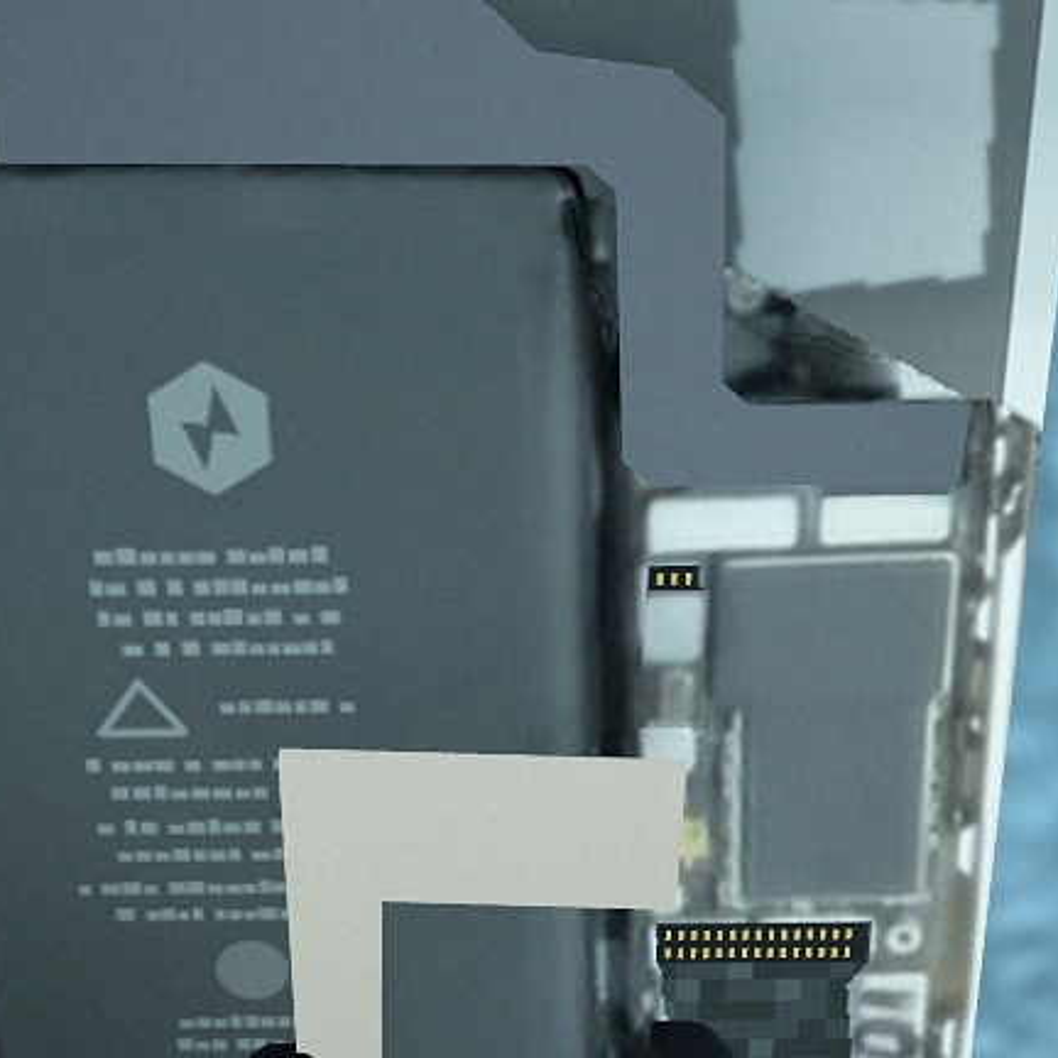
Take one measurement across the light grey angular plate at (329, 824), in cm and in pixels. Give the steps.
Physical size ≈ 1.9 cm
Opposite edges: (286, 903), (675, 903)
Size in pixels = 675 − 286 = 389 px
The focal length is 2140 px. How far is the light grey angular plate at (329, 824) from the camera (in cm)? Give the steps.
Distance from the camera = focal length × physical size / size in pixels = 2140 × 1.9 / 389 = 10.5 cm
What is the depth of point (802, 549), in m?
0.121
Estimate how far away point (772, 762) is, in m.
0.127
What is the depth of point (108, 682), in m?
0.125
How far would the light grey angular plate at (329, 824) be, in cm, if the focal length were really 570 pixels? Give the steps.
Distance from the camera = focal length × physical size / size in pixels = 570 × 1.9 / 389 = 2.8 cm
